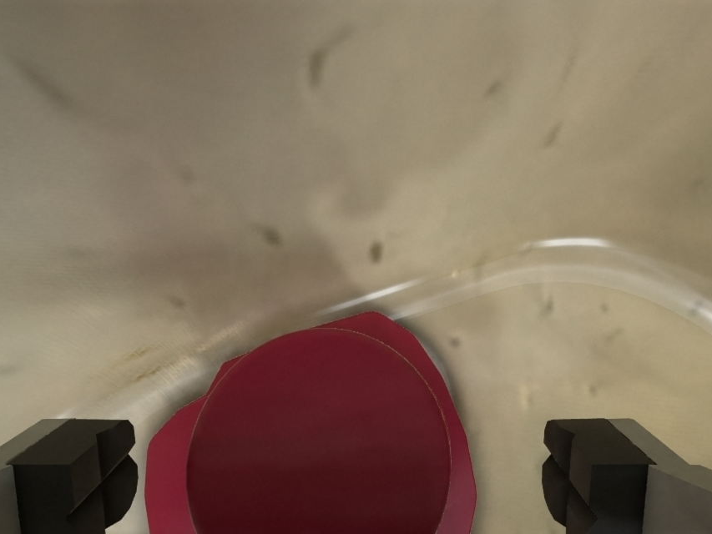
How much farther from the viewer is the surface at [454, 509] than the surface at [258, 442]?

About 0.079 m

If I drew a straight line from the surface at [379, 480] to the surface at [390, 435], how long would it be?

About 0.008 m

Give the depth of the surface at [390, 435] relative to the camera.

About 0.081 m

How far away does the surface at [642, 529] sit from the point where this was shot?

About 0.065 m

What depth does the camera see the surface at [379, 480] at?

About 0.078 m

